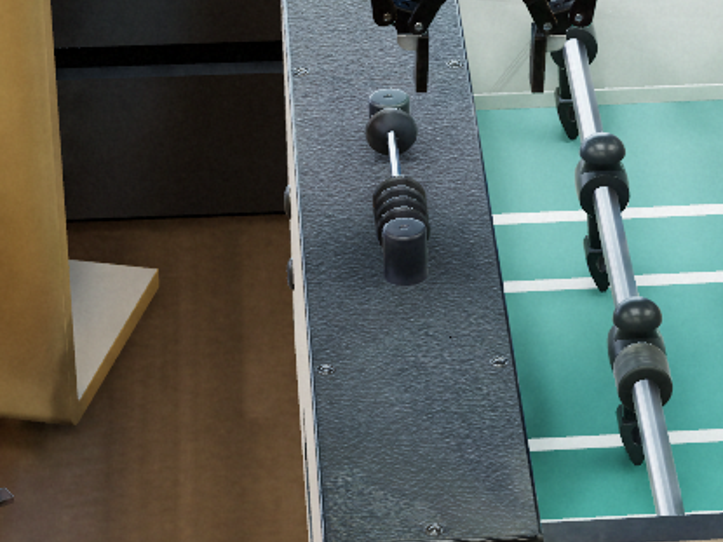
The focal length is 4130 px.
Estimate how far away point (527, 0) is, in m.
2.370
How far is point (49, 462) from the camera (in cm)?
383.6
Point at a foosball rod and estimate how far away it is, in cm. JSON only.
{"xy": [614, 272], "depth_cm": 251.4}
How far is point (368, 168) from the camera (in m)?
2.554
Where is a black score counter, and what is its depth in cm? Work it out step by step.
Location: (413, 244)
Edge pixels: (405, 217), (405, 285)
Apparent size = 285 - 217 = 68 px
Actual size ≈ 4.0 cm
Distance = focal length * actual size / apparent size = 4130 * 4.0 / 68 = 242.9 cm
